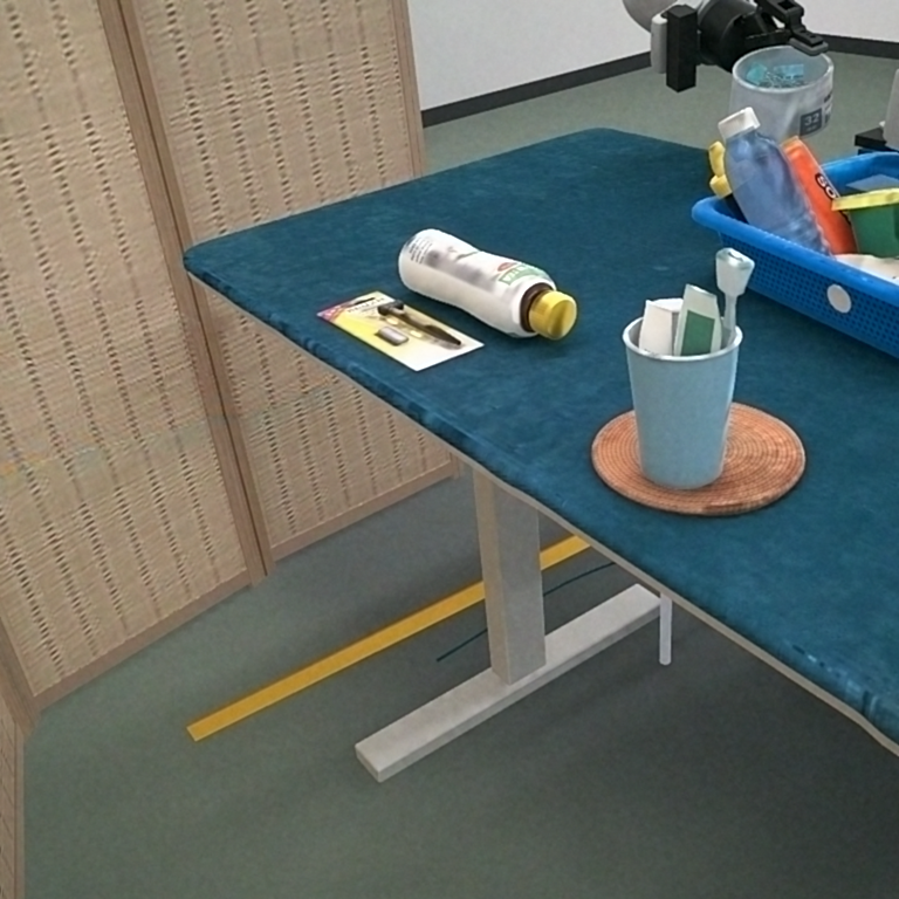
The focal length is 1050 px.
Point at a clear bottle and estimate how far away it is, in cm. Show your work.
Location: (770, 199)
Endpoints: (745, 216), (802, 188)
Size in the image = √((802 - 745)² + (216 - 188)²) = 64 px
Real size ≈ 5.5 cm
Depth = focal length · real size / size in the image = 1050 · 5.5 / 64 = 90.2 cm
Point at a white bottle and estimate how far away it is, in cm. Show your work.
Location: (475, 270)
Endpoints: (462, 308), (485, 254)
Size in the image = √((485 - 462)² + (308 - 254)²) = 59 px
Real size ≈ 5.7 cm
Depth = focal length · real size / size in the image = 1050 · 5.7 / 59 = 101.4 cm
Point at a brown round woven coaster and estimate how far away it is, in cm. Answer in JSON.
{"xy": [756, 440], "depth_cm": 79.8}
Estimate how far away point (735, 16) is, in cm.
118.5
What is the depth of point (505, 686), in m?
1.712
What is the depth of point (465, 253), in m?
1.035
